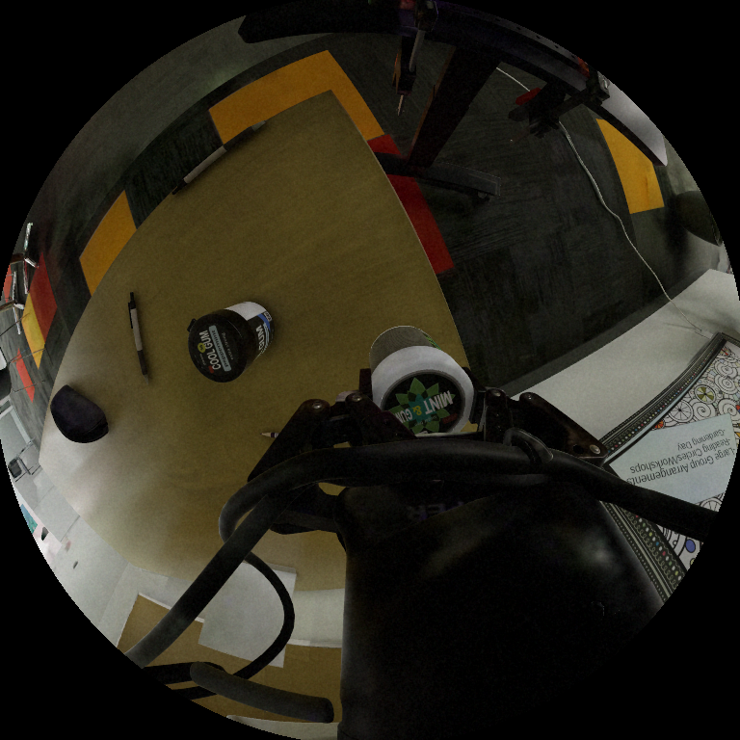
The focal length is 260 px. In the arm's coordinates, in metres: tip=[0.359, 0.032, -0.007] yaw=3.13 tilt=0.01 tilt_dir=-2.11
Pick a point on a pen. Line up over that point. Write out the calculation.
Pen: pixel (136, 333)
Going straight down, the gripper lands at: (405, 357)
Gap right in the picture ≈ -0.356 m
Gap up in the picture ≈ 0.024 m
Picture right, in the arm's axes = (cos(yaw), sin(yaw)) = (cos(3.13), sin(3.13)) = (-1.000, 0.012)
Picture up, in the arm's axes = (-sin(yaw), cos(yaw)) = (-0.012, -1.000)
Move = gap right · picture right + gap up · picture up = -0.356 · (-1.000, 0.012) + 0.024 · (-0.012, -1.000) = (0.356, -0.028) m
Target = tip + move = (0.359, 0.032) + (0.356, -0.028) = (0.715, 0.004) m
Distance to move = √(0.356² + (-0.028)²) = 0.357 m
Already lined up (within 0.02 m)? 0.357 ≥ 0.02, so no
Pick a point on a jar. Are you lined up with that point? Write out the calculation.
Jar: pixel (257, 314)
Going straight down, the gripper lands at: (405, 357)
Gap right in the picture ≈ -0.139 m
Gap up in the picture ≈ 0.032 m
Picture right, in the arm's axes = (cos(yaw), sin(yaw)) = (cos(3.13), sin(3.13)) = (-1.000, 0.012)
Picture up, in the arm's axes = (-sin(yaw), cos(yaw)) = (-0.012, -1.000)
Move = gap right · picture right + gap up · picture up = -0.139 · (-1.000, 0.012) + 0.032 · (-0.012, -1.000) = (0.139, -0.034) m
Target = tip + move = (0.359, 0.032) + (0.139, -0.034) = (0.498, -0.002) m
Distance to move = √(0.139² + (-0.034)²) = 0.143 m
Lined up (within 0.02 m)? 0.143 ≥ 0.02, so no
